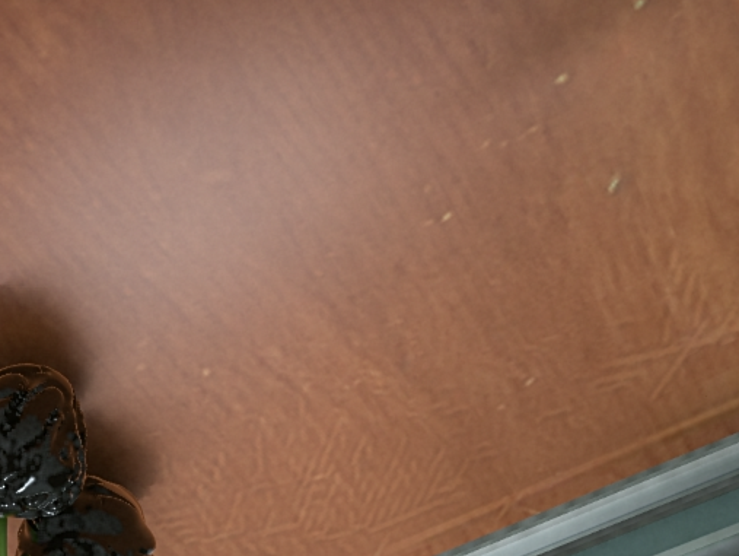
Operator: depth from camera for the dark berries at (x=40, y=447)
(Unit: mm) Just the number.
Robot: 147
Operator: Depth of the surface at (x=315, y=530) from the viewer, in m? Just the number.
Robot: 0.209
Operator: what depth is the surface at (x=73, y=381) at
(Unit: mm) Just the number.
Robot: 174
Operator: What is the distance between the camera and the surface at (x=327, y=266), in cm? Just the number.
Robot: 16.8
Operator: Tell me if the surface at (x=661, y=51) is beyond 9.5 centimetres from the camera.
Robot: yes
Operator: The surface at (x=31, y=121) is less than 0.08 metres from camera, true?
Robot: no
